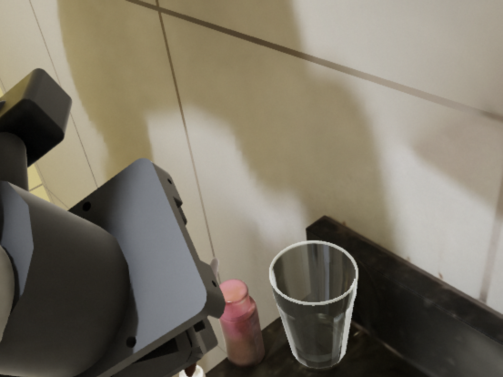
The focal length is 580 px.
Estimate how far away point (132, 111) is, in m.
0.72
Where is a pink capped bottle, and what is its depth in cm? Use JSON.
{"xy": [237, 335], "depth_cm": 46.3}
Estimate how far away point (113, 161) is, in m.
0.88
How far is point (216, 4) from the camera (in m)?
0.47
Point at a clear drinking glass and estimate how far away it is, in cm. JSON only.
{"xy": [299, 269], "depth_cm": 47.5}
